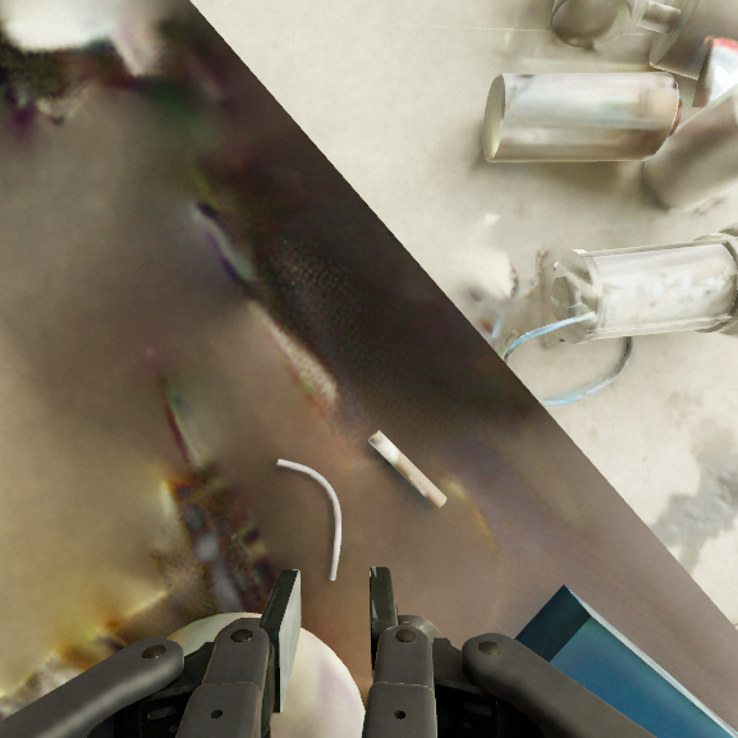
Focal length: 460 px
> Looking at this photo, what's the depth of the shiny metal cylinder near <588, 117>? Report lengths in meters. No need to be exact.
0.75 m.
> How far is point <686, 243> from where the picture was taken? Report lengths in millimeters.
716 mm.
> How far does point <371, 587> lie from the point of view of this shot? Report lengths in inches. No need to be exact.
5 in.
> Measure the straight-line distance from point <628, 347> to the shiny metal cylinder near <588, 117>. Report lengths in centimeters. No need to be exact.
40 cm.
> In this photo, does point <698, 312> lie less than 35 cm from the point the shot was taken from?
No.
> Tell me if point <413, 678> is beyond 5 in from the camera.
No.
